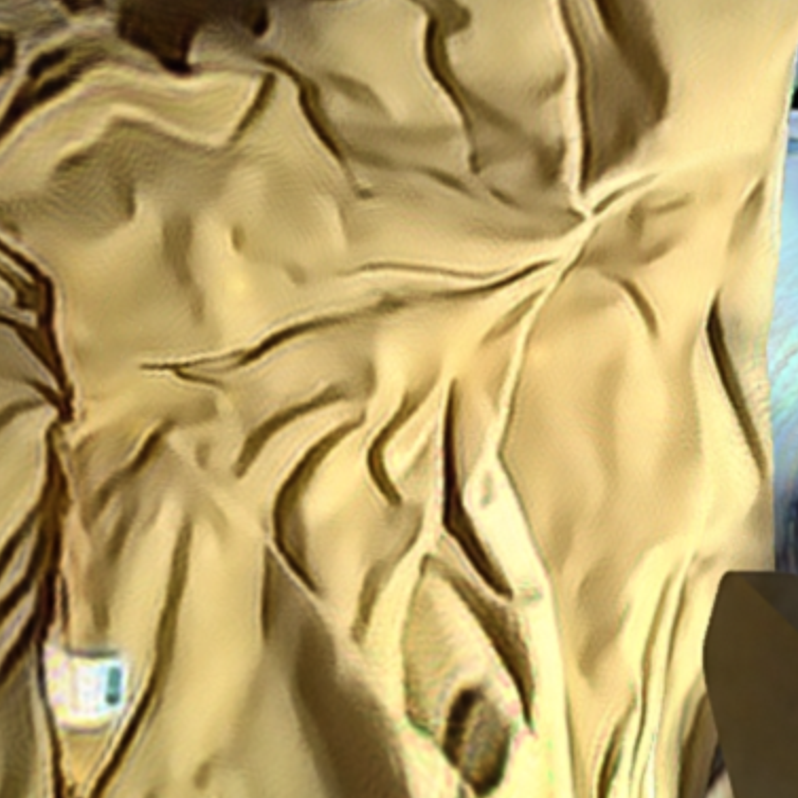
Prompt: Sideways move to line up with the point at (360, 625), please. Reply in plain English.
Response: My estimate is 10 millimeters right.

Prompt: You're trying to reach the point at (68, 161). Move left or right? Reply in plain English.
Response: I'd say left.

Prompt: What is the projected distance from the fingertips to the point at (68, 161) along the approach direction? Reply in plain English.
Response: Roughly 159 millimeters ahead of the tips.

